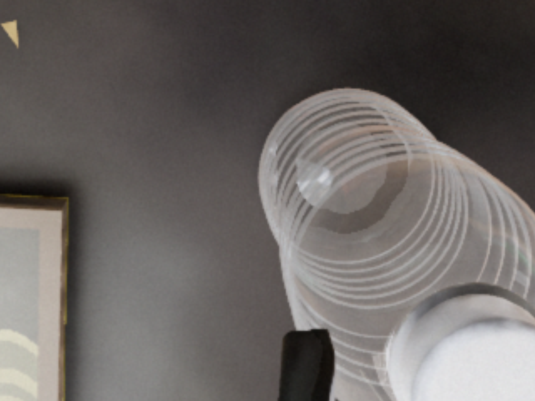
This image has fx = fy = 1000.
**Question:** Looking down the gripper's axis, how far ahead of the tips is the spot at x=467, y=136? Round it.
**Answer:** 0.20 metres

